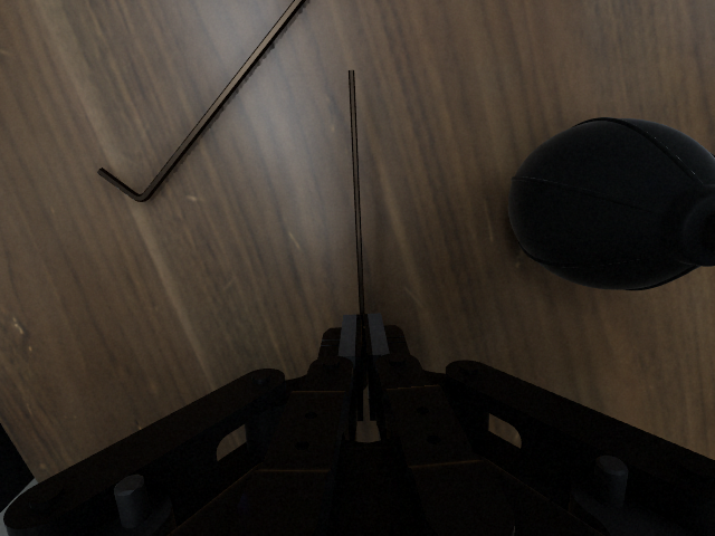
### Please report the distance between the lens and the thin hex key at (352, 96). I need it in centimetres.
13.6cm

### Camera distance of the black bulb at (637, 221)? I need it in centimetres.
9.8cm

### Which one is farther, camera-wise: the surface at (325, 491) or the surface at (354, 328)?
the surface at (354, 328)

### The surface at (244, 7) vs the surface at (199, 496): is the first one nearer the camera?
nope

